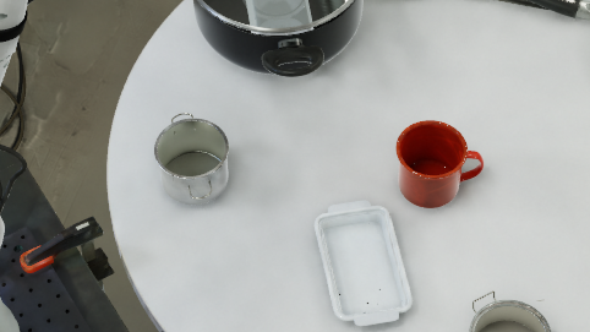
The width across the white tray at (367, 292) works out to 0.10 m.
The real width of the red mug at (438, 152) is roughly 0.11 m.
